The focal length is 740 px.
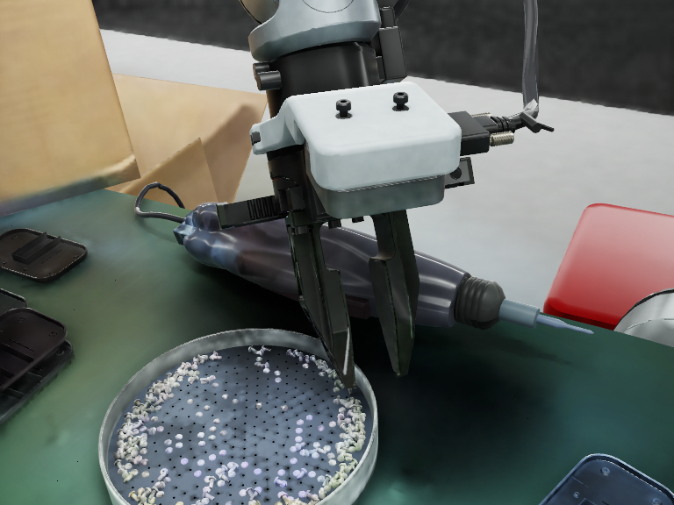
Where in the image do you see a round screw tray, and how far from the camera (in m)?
(256, 444), 0.316 m

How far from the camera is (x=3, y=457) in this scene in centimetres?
32.9

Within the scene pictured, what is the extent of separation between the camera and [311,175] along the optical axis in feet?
0.864

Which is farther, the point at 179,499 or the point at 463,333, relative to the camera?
the point at 463,333

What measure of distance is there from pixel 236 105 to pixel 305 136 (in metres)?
0.857

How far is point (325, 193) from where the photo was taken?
24.4cm

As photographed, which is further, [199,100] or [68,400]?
[199,100]

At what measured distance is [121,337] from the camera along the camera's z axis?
39.5 cm

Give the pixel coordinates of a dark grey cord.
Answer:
(165, 216)

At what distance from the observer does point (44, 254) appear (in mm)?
464

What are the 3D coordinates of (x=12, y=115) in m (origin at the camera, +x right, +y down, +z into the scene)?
(-0.212, -0.090, 0.483)

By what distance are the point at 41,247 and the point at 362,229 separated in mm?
1447

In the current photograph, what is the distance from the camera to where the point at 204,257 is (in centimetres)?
42.9

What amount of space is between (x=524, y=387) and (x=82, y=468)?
0.204 meters

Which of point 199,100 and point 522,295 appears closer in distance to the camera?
point 199,100

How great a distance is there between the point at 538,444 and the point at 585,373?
5.4 cm

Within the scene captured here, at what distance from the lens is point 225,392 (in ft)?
1.128

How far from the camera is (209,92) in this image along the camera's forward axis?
3.576 ft

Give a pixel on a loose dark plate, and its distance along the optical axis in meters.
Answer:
(48, 250), 0.467 meters

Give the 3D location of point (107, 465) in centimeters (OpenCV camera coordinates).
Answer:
(-9.6, 8.9, 31.0)
